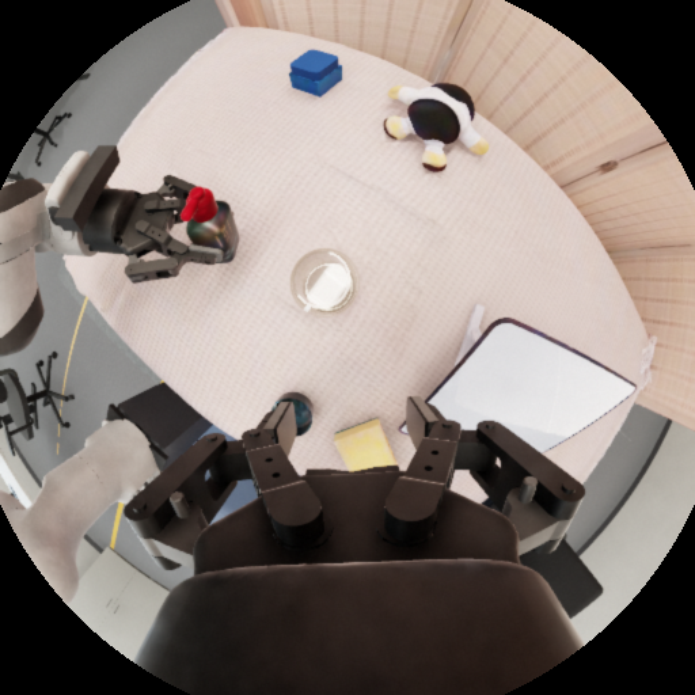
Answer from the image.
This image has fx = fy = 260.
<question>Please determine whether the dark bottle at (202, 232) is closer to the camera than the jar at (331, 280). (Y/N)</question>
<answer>Y</answer>
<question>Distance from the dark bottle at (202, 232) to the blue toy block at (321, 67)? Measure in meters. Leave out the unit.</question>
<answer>0.328</answer>
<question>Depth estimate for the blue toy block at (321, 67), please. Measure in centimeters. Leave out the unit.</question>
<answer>23.1</answer>
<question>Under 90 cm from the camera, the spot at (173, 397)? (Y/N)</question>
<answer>Y</answer>
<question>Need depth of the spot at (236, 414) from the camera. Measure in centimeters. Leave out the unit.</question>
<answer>37.9</answer>
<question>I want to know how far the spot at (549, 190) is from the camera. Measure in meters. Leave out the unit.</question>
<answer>0.315</answer>
